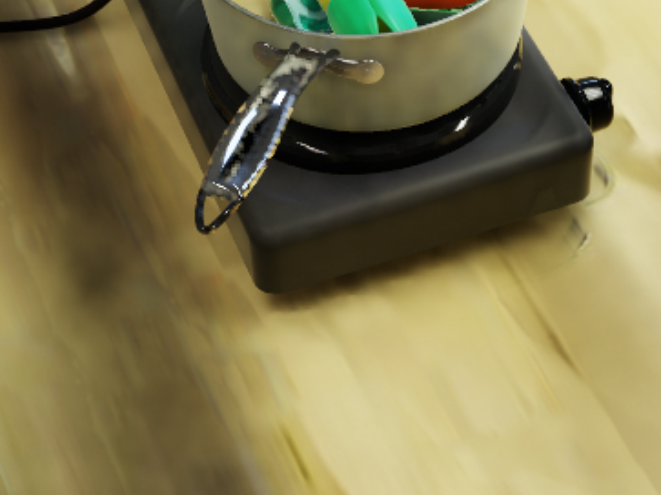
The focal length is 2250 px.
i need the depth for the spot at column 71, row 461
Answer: Roughly 112.5 centimetres
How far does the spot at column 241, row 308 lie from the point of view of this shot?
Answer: Roughly 118.6 centimetres
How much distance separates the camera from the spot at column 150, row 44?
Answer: Roughly 127.1 centimetres
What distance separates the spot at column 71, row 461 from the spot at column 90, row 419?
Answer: Roughly 2.7 centimetres
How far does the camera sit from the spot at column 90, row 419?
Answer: Roughly 114.2 centimetres
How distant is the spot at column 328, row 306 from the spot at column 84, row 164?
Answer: Roughly 17.5 centimetres
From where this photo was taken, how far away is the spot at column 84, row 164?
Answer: Roughly 126.0 centimetres
